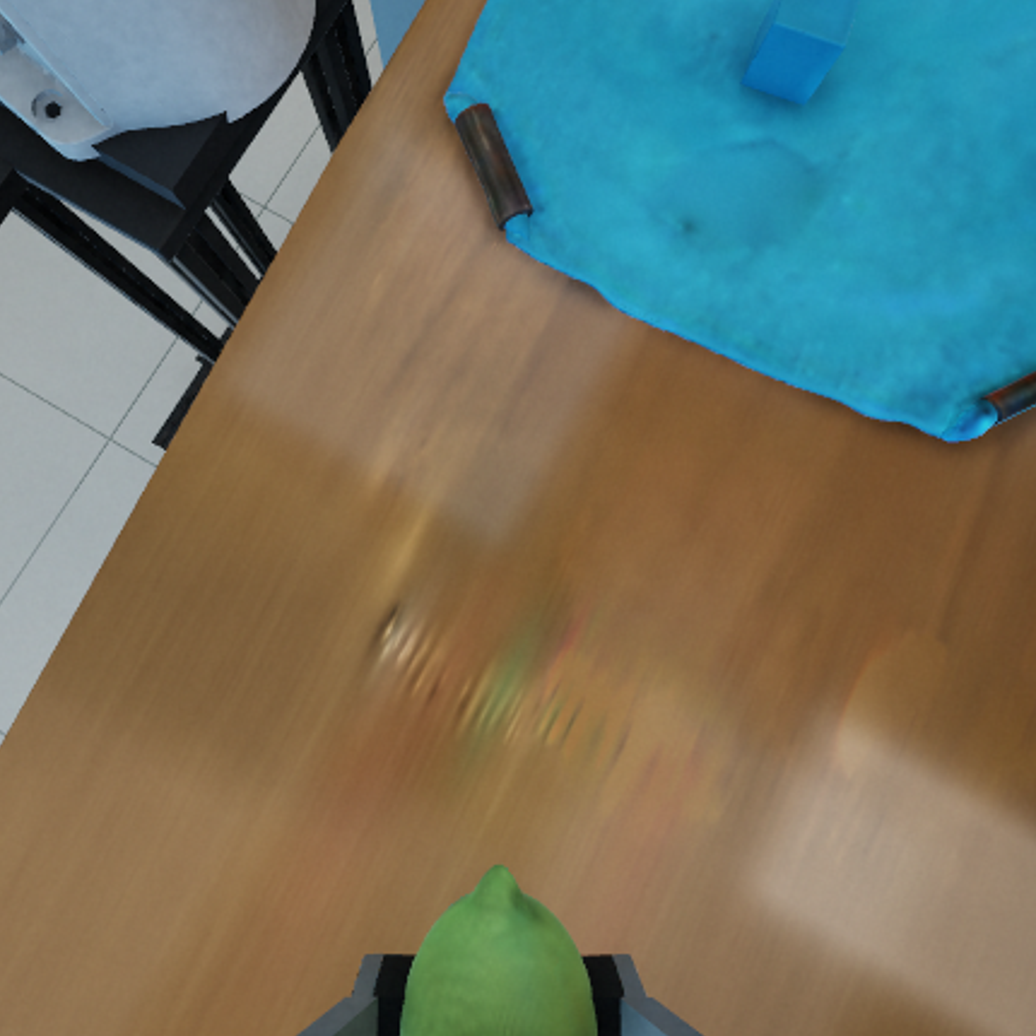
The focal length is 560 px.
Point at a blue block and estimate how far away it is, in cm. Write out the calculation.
Pixel: (808, 34)
Endpoints: (764, 21), (845, 48)
Apparent size = sqrt((845 - 764)^2 + (48 - 21)^2) = 85 px
Real size: about 3.2 cm
Distance from the camera = focal length * real size / apparent size = 560 * 3.2 / 85 = 21.1 cm
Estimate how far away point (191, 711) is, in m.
0.210
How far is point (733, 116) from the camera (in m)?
0.235
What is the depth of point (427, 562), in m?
0.217
